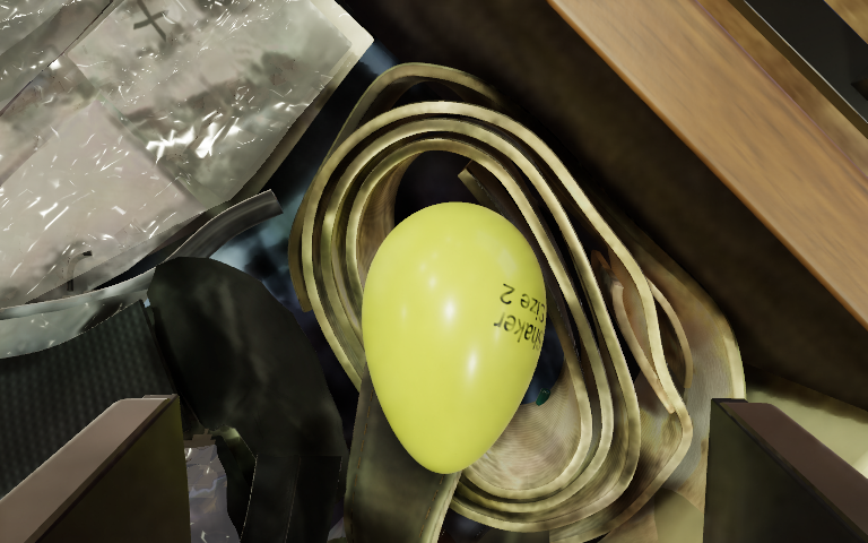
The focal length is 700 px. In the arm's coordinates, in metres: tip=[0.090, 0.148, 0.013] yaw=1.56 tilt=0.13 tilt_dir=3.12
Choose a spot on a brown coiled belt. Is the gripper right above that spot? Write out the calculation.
Brown coiled belt: pixel (648, 438)
Where the gripper would land: (440, 388)
Gap right in the image ≈ 0.054 m
Gap up in the image ≈ -0.025 m
Image right, in the arm's axes = (cos(yaw), sin(yaw)) = (cos(1.56), sin(1.56)) = (0.011, 1.000)
Image up, in the arm's axes = (-sin(yaw), cos(yaw)) = (-1.000, 0.011)
Move = gap right * image right + gap up * image up = 0.054 * (0.011, 1.000) + (-0.025) * (-1.000, 0.011) = (0.026, 0.054) m
New position = tip + move = (0.090, 0.148) + (0.026, 0.054) = (0.116, 0.202) m
Length of the move = sqrt(0.026^2 + 0.054^2) = 0.060 m
Lined up (within 0.02 m)? 0.060 >= 0.02, so no
